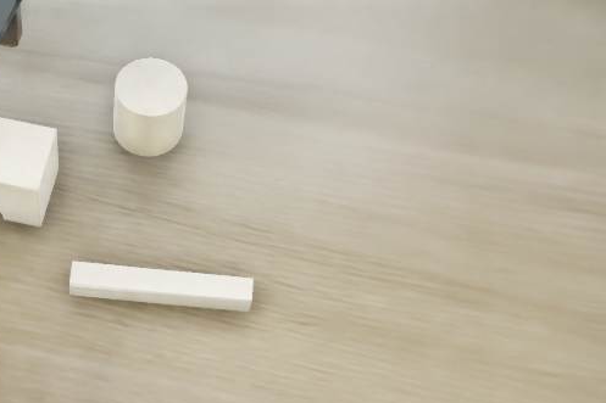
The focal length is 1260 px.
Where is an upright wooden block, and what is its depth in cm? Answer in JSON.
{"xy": [137, 122], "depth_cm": 50.1}
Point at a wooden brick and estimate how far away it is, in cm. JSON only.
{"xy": [163, 294], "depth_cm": 48.3}
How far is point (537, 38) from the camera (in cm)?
55.7
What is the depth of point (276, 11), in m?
0.560
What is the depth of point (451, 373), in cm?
48.1
